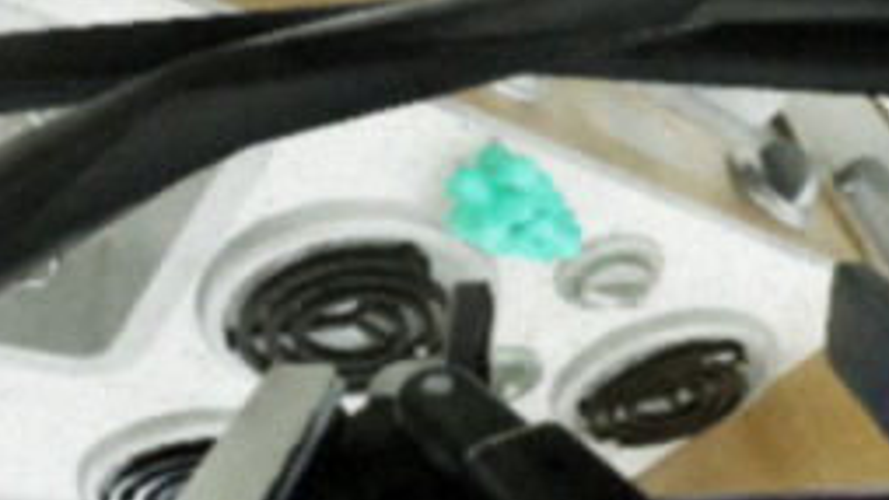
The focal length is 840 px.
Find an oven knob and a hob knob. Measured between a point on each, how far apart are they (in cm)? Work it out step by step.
Oven knob: pixel (792, 176), depth ≈ 44.8 cm
Hob knob: pixel (600, 284), depth ≈ 38.8 cm
Offset across the image ≈ 12.2 cm
Depth offset = 44.8 - 38.8 = 6.0 cm
Straight-line distance = √(offset across the image² + depth offset²) = √(12.2² + 6.0²) = 13.6 cm
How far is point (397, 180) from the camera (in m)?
0.33
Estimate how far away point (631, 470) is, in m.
0.58
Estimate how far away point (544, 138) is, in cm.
34.7
